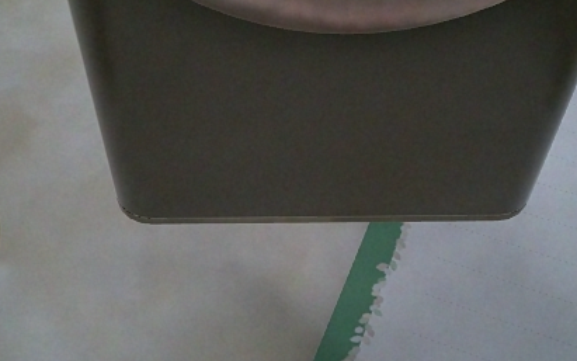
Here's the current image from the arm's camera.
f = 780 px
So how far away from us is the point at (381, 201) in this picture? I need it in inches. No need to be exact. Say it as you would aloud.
Four inches
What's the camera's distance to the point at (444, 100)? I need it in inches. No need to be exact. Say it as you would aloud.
Three inches
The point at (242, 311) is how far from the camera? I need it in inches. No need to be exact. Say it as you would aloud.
Eight inches
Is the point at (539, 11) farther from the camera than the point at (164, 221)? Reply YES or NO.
NO
